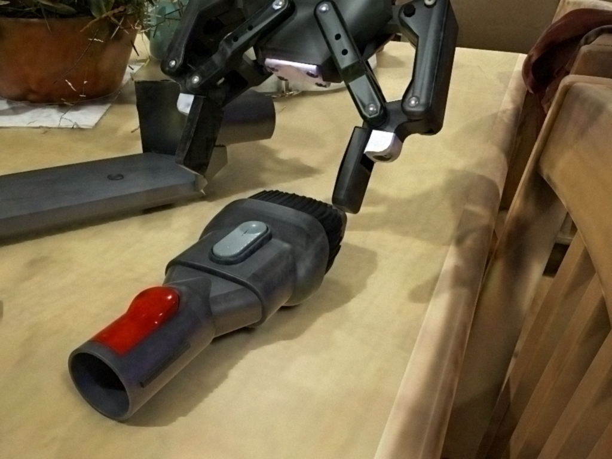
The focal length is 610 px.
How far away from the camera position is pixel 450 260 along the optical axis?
1.236 feet

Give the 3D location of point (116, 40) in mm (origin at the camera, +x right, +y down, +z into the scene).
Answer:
(-197, -197, 638)

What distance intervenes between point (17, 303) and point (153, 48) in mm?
619

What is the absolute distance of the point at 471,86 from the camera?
79.4 cm

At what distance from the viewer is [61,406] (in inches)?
10.01

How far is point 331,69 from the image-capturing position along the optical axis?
0.969ft

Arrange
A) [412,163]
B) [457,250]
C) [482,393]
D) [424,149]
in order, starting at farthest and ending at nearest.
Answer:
[424,149] > [412,163] > [482,393] > [457,250]

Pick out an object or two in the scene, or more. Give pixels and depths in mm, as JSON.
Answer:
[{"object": "grey gadget", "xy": [212, 278], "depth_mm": 289}]

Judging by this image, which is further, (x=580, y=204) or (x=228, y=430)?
(x=580, y=204)

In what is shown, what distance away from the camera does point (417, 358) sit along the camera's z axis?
291 millimetres

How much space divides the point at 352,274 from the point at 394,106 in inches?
4.52

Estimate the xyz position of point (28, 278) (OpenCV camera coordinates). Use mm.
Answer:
(-154, 27, 342)

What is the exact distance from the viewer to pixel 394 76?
83.3 centimetres

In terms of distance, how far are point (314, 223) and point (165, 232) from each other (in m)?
0.123

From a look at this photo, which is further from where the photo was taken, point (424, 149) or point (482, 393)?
point (424, 149)

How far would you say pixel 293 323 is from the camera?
0.312m

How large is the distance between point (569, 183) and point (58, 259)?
0.295 metres

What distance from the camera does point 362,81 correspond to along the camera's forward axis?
28.1 cm
